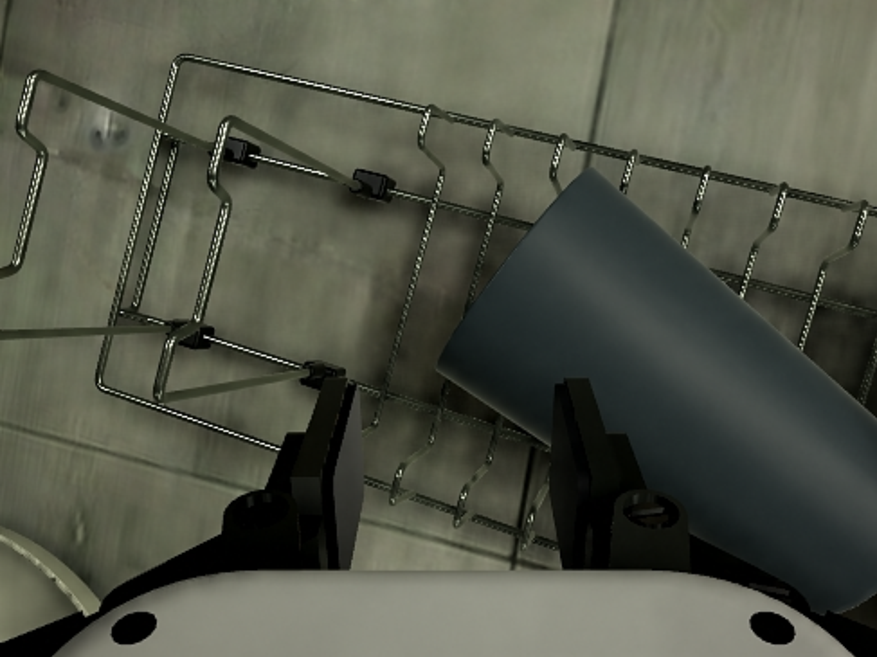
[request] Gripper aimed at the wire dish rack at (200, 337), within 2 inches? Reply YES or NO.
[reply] NO
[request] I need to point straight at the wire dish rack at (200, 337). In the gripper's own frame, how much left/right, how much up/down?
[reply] To line the gripper up with the wire dish rack at (200, 337) in its own frame, it should move 4.6 inches left and 2.1 inches down.
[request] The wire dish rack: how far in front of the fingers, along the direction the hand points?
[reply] Along the tool axis, the wire dish rack sits beyond the tool tip by 6.5 inches.
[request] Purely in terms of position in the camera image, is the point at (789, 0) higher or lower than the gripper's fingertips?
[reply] The point at (789, 0) is higher in the camera image.
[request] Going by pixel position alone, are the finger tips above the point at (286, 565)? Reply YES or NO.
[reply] YES.
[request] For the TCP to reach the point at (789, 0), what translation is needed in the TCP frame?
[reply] In gripper coordinates, the offset from the fingertips to the point at (789, 0) is 5.2 inches right, 3.5 inches up and 7.1 inches forward.
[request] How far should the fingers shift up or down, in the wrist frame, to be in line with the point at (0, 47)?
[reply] In the wrist view, the vertical jog that puts the tool tip in line with the point at (0, 47) is 2.5 inches up.
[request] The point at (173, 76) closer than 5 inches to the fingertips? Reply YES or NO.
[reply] NO
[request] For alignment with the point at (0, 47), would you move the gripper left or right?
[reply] Relative to the end effector, the point at (0, 47) falls on the left.
